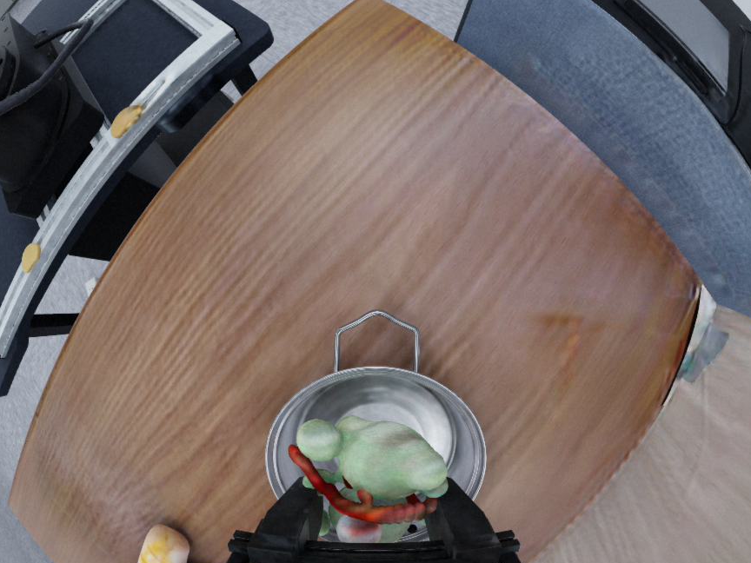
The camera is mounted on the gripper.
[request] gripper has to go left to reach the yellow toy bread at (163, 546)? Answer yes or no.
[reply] yes
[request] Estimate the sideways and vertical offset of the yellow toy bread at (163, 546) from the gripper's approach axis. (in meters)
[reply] 0.130 left / 0.075 down
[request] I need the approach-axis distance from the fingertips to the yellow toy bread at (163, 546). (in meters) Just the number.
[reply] 0.013
